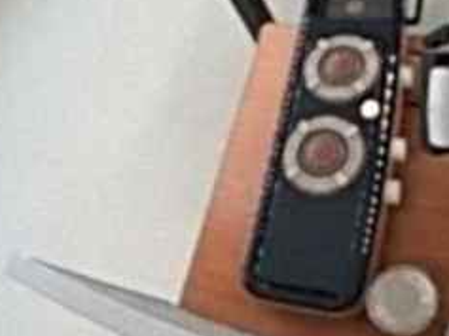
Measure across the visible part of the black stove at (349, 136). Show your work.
Physical span ≈ 15.3 cm
Endpoints: (276, 119), (405, 150)
Span in the image = √((405 - 276)² + (150 - 119)²) = 133 px
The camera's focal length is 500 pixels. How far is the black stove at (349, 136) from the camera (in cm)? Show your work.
Distance = focal length · physical span / span in the image = 500 · 15.3 / 133 = 57.5 cm
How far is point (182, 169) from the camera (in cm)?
154.0
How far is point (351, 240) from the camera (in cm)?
48.3
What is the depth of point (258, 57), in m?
0.711
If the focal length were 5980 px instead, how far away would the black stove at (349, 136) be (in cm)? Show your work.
Distance = focal length · physical span / span in the image = 5980 · 15.3 / 133 = 687.9 cm
